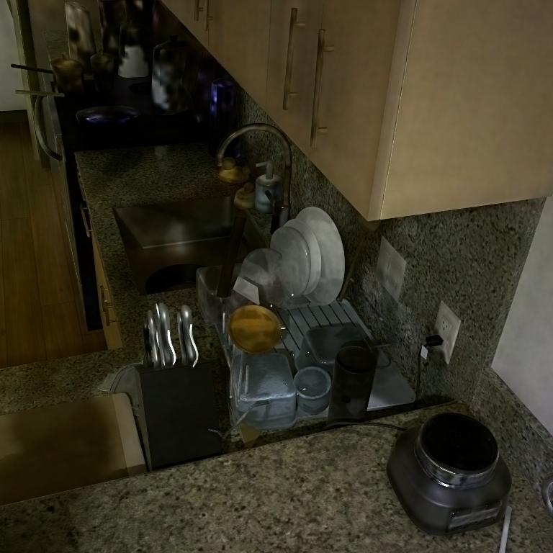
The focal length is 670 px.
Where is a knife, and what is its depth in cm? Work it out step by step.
Position in the image: (194, 359)
Opposite edges: (186, 304), (193, 367)
Size in pixels = √((193 - 186)² + (367 - 304)²) = 63 px
Actual size ≈ 11.5 cm
Depth = focal length × actual size / size in pixels = 670 × 11.5 / 63 = 122.3 cm
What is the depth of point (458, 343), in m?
1.32
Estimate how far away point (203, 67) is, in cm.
245.4
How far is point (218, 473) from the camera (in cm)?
114.2
